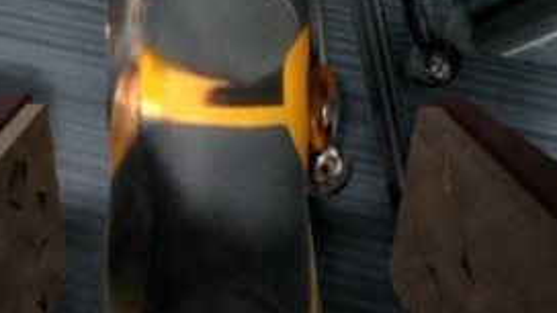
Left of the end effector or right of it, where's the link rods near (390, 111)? right
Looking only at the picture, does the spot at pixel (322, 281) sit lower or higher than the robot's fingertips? lower
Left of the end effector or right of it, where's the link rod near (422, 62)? right
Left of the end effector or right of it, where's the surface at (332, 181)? right
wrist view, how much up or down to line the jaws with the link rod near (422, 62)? 0.5 centimeters up
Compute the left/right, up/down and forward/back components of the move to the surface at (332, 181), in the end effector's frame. 1.9 centimeters right; 1.3 centimeters down; 3.2 centimeters forward
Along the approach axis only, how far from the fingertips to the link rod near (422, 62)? roughly 4.4 centimeters
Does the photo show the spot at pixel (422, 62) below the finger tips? no
